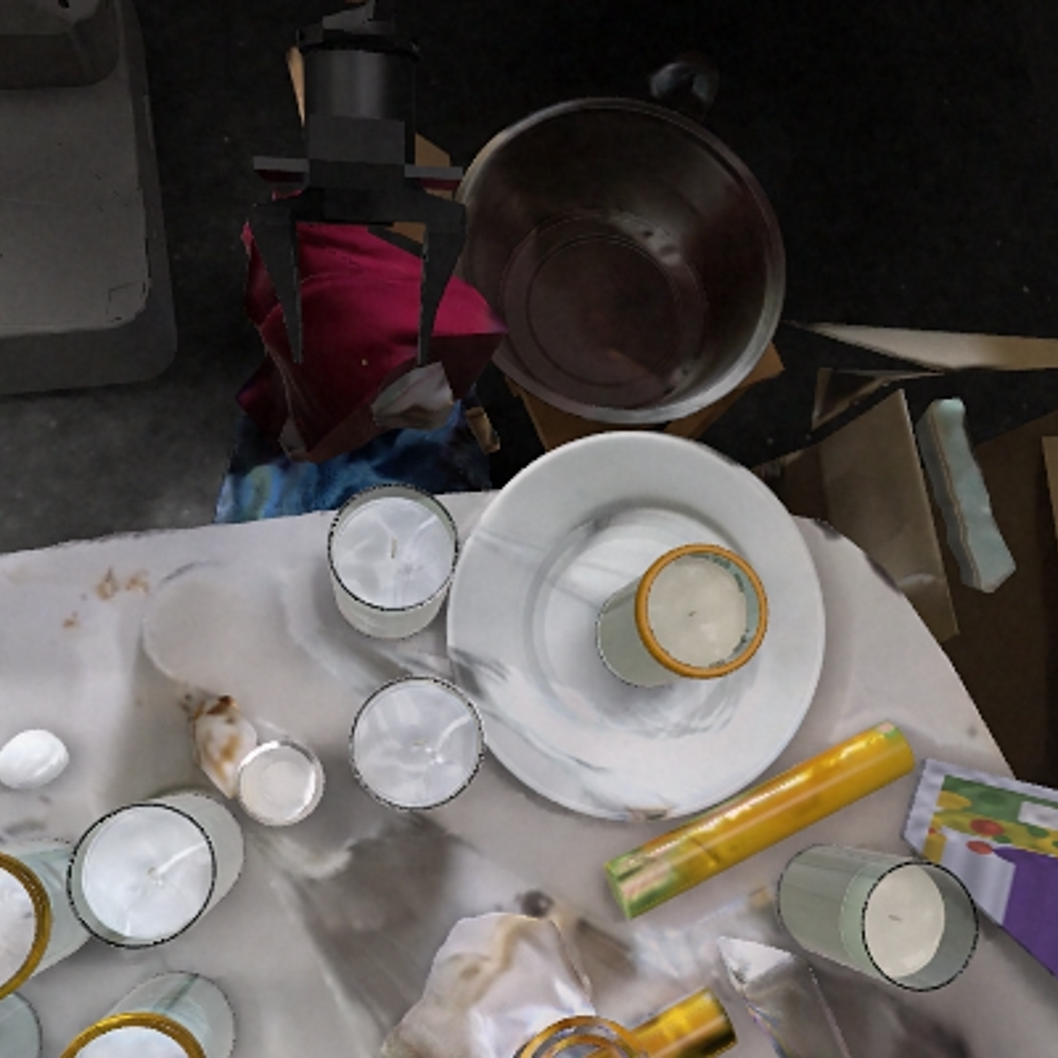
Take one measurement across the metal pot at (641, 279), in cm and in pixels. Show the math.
True size ~ 31.1 cm
Edge pixels: (618, 98), (618, 425)
Apparent size = 425 - 98 = 327 px
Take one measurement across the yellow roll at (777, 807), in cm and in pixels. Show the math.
True size ~ 21.6 cm
Edge pixels: (614, 894), (907, 740)
Apparent size = sqrt((907 - 614)**2 + (894 - 740)**2) = 331 px
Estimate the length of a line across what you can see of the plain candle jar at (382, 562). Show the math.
True size ~ 7.0 cm
Edge pixels: (328, 562), (456, 562)
Apparent size = 456 - 328 = 128 px
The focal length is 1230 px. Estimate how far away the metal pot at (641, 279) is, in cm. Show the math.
Distance = focal length * true size / apparent size = 1230 * 31.1 / 327 = 117.0 cm
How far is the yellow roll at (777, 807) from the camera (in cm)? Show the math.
Distance = focal length * true size / apparent size = 1230 * 21.6 / 331 = 80.3 cm
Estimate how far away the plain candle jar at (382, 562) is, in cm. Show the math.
Distance = focal length * true size / apparent size = 1230 * 7.0 / 128 = 67.3 cm
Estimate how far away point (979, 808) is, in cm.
82.6
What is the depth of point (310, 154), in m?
0.540
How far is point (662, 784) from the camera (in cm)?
78.7
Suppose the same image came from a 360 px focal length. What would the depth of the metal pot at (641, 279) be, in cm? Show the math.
Distance = focal length * true size / apparent size = 360 * 31.1 / 327 = 34.2 cm
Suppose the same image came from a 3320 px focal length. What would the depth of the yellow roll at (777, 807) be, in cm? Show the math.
Distance = focal length * true size / apparent size = 3320 * 21.6 / 331 = 216.7 cm
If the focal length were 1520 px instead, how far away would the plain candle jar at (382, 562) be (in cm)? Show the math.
Distance = focal length * true size / apparent size = 1520 * 7.0 / 128 = 83.1 cm
